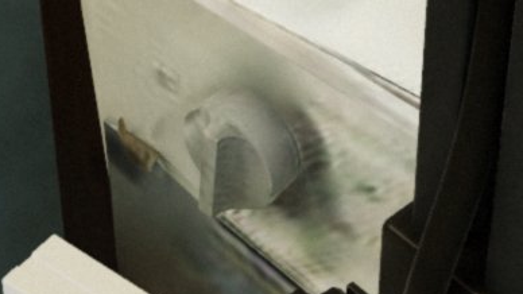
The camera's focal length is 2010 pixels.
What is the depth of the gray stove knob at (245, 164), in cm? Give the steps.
Physical span ≈ 4.0 cm
Edge pixels: (228, 86), (255, 208)
Apparent span = √((255 − 228)² + (208 − 86)²) = 125 px
Distance = focal length × physical span / apparent span = 2010 × 4.0 / 125 = 64.3 cm
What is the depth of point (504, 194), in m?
0.239
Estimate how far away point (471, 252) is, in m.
0.257
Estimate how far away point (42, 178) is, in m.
1.008
